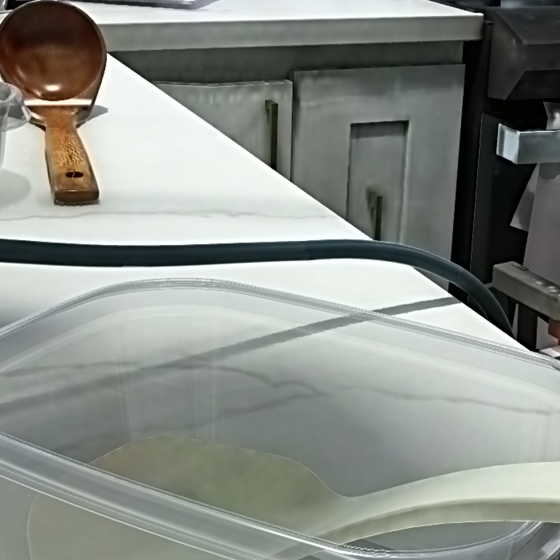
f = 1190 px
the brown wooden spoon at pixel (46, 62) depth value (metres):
0.87
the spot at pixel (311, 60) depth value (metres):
1.42
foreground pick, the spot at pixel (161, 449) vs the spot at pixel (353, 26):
spot at pixel (161, 449)
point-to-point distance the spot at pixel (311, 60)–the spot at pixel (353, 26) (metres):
0.07
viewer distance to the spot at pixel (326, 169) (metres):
1.46
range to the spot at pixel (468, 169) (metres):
1.53
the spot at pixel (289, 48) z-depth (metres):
1.41
